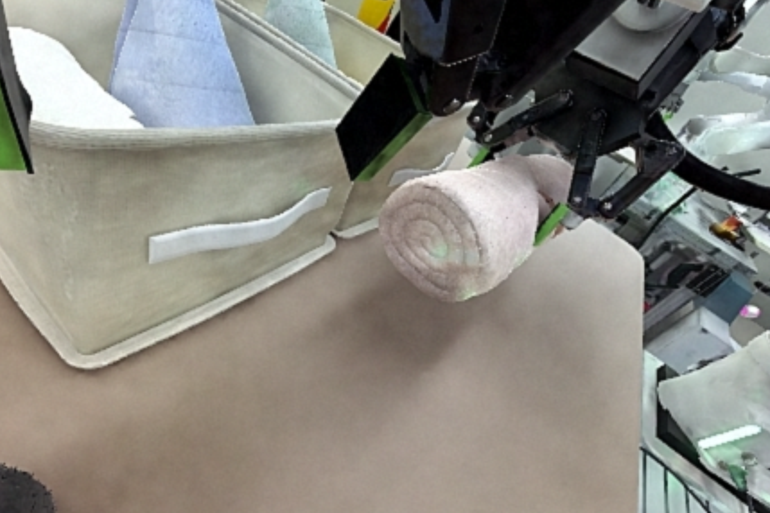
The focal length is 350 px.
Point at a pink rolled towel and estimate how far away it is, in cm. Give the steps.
Position in the image: (451, 239)
Opposite edges: (468, 168), (497, 283)
Span in pixels = sqrt((497 - 468)**2 + (283 - 168)**2) = 119 px
Real span ~ 7.5 cm
Depth = focal length * real span / span in pixels = 350 * 7.5 / 119 = 22.1 cm
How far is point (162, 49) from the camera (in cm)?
26.7
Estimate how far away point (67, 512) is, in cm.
15.7
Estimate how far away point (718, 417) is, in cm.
49.2
